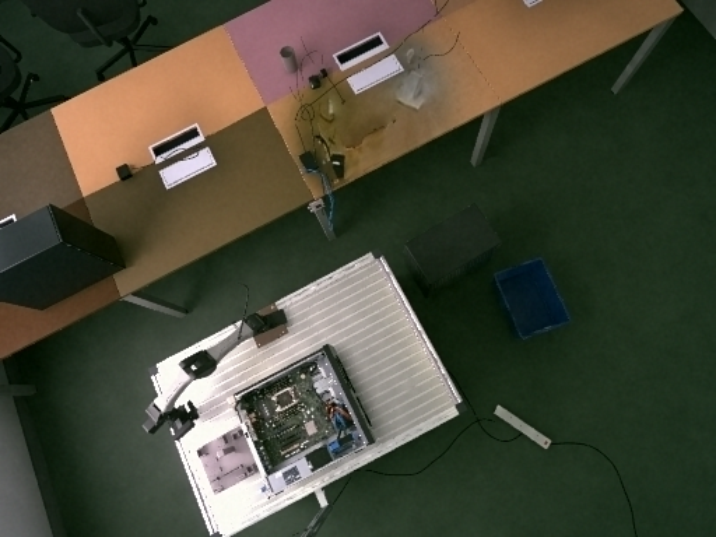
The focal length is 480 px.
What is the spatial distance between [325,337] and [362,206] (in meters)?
1.259

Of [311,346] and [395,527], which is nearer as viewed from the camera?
[311,346]

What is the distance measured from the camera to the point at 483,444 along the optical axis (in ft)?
8.944

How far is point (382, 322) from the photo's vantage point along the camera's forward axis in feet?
6.941

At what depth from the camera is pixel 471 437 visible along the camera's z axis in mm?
2740

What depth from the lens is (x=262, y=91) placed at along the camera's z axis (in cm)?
255.3

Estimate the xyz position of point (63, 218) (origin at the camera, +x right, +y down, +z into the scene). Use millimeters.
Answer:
(-1241, -209, 2012)

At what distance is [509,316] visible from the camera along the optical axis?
9.023 feet

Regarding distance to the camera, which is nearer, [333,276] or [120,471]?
[333,276]

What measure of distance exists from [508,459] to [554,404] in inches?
16.11

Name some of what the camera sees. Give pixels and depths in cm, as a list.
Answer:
- blue crate [525, 315]: 287.6 cm
- open computer case [265, 409]: 204.9 cm
- dark rectangular box [455, 249]: 256.7 cm
- power strip [540, 438]: 267.4 cm
- computer tower [41, 276]: 207.7 cm

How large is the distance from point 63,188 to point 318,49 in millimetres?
1539

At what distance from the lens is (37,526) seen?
2656mm

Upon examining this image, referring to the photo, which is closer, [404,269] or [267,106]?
[267,106]

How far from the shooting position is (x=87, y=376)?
302.7 centimetres

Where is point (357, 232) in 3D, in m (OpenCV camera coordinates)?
(-0.005, -0.232, 3.104)

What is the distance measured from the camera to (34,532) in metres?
2.622

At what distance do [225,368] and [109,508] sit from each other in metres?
1.469
